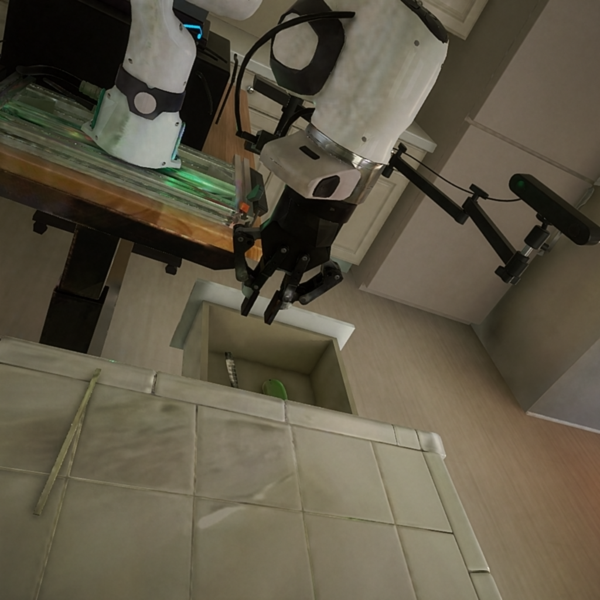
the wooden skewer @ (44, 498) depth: 415 millimeters
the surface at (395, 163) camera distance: 1216 millimeters
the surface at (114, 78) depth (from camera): 1084 millimeters
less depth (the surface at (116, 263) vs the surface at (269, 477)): the surface at (269, 477)
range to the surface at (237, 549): 455 millimeters
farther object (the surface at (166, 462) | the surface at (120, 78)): the surface at (120, 78)
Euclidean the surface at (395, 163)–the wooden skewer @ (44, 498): 1028 millimeters
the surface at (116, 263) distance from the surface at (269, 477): 1709 millimeters
